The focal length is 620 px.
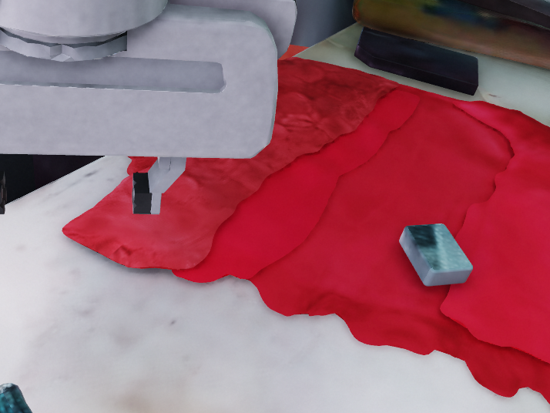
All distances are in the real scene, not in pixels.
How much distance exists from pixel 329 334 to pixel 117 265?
0.641 ft

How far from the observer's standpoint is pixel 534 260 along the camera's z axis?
65.0cm

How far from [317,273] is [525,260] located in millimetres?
223

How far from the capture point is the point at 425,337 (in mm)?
550

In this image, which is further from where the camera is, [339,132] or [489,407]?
[339,132]

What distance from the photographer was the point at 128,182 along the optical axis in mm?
618

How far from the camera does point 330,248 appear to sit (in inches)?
24.07

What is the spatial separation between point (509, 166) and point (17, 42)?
2.175 feet

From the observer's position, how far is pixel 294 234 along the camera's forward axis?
612mm

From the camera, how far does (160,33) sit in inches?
10.26

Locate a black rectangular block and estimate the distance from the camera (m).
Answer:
(406, 60), 0.927 m

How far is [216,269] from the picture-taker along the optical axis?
558 millimetres

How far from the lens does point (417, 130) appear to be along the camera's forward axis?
2.669 ft

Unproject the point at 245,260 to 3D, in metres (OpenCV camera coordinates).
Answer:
(-0.028, 0.050, 0.573)

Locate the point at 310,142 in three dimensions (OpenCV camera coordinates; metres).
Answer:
(0.041, -0.074, 0.731)

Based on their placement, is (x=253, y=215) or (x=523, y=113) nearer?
(x=253, y=215)

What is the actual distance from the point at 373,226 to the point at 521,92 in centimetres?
45.4

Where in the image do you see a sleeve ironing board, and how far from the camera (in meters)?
(538, 6), 0.976 meters

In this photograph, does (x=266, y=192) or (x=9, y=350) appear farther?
(x=266, y=192)

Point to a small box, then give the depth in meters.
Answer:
(448, 260), 0.587 meters
